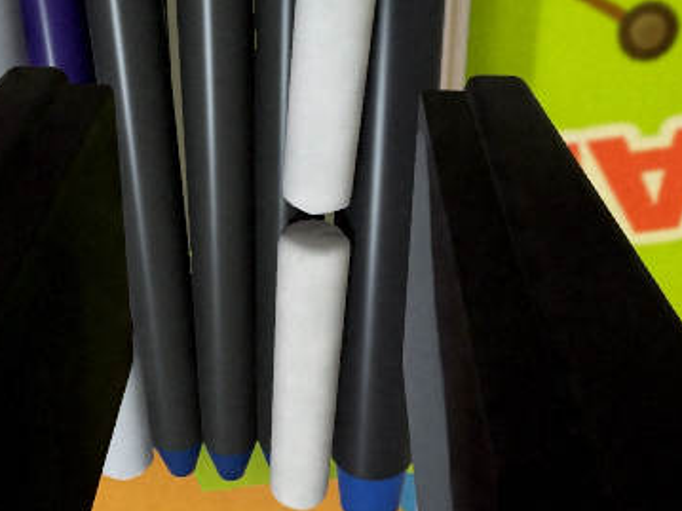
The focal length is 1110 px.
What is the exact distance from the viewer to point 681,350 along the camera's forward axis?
4.5 cm

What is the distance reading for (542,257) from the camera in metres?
0.052

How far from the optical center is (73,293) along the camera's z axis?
0.205ft

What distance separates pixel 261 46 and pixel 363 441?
0.185 ft

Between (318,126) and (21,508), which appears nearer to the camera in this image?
(21,508)

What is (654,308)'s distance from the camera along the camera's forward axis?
0.048 metres

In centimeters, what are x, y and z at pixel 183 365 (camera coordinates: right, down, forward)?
(-2.2, 1.5, 15.4)

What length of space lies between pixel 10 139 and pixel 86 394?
16 millimetres

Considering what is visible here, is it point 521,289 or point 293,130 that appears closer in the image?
point 521,289

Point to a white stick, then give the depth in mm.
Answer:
[337,54], 123 mm

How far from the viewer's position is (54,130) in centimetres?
6.6

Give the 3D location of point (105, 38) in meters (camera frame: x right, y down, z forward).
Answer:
(-0.028, -0.025, 0.130)

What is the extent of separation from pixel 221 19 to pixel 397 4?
0.021m

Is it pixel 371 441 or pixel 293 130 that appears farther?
pixel 371 441

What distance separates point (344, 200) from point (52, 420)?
79 millimetres

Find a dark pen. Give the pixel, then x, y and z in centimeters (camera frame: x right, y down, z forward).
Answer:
(213,86), at (-1.5, -2.0, 13.2)

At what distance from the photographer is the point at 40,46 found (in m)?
0.131

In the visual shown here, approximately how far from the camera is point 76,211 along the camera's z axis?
0.063m

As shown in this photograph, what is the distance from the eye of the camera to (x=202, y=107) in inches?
5.27
